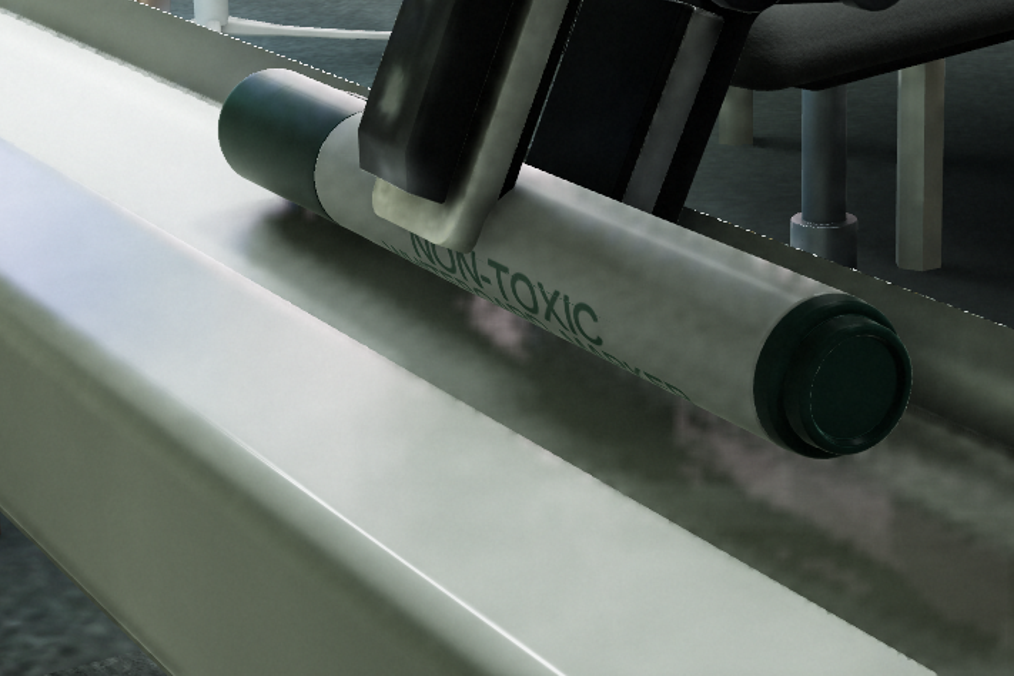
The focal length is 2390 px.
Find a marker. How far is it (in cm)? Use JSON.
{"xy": [750, 372], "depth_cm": 23.7}
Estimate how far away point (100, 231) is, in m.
0.26
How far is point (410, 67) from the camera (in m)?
0.29
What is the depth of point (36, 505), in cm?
23.9
